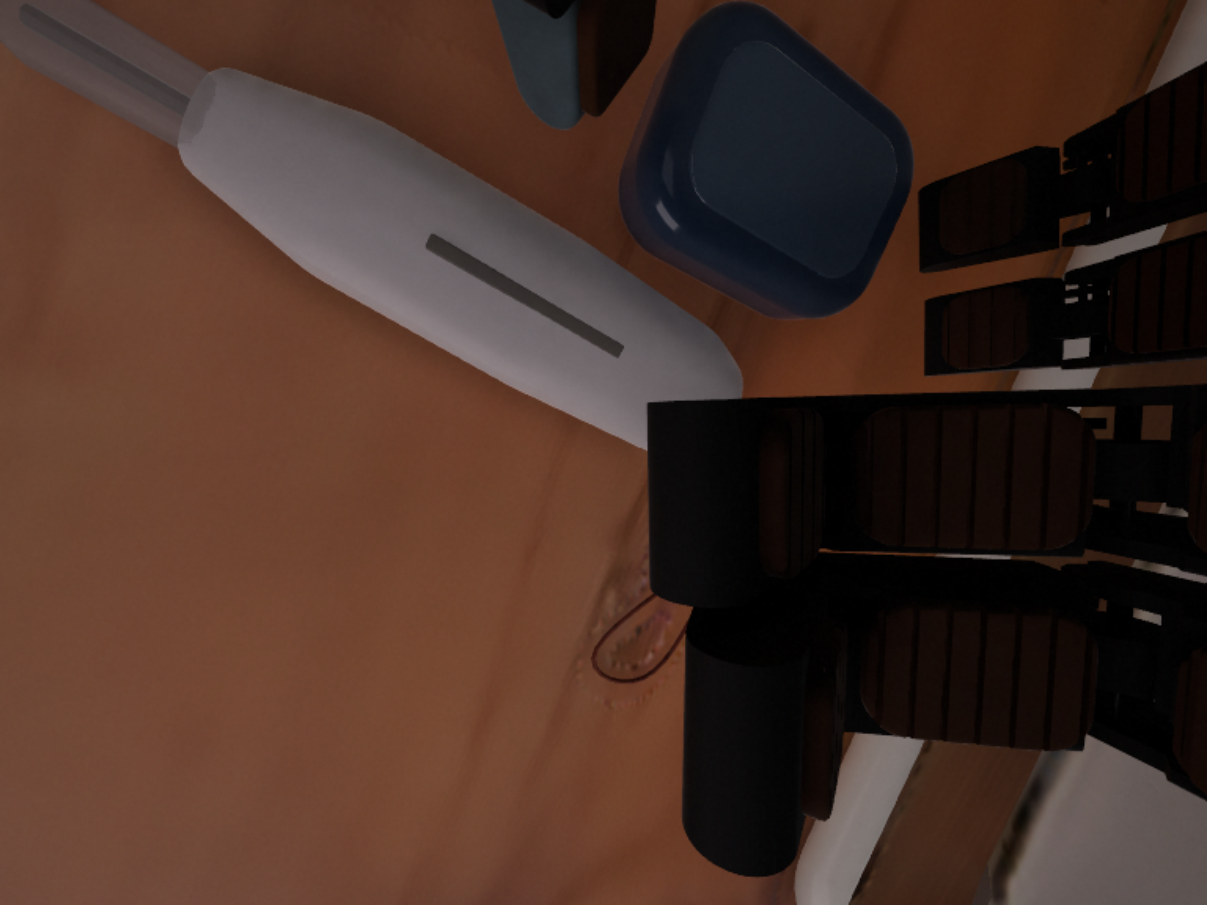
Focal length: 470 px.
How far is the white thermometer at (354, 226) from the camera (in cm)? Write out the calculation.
Real size ≈ 3.1 cm
Edges: (322, 281), (407, 136)
Apparent size = sqrt((407 - 322)^2 + (281 - 136)^2) = 168 px
Distance = focal length * real size / apparent size = 470 * 3.1 / 168 = 8.7 cm
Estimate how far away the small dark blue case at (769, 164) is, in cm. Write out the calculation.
Real size ≈ 6.3 cm
Edges: (645, 98), (894, 230)
Apparent size = sqrt((894 - 645)^2 + (230 - 98)^2) = 282 px
Distance = focal length * real size / apparent size = 470 * 6.3 / 282 = 10.5 cm
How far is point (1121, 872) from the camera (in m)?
0.123
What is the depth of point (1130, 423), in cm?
6.2
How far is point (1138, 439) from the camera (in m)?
0.062
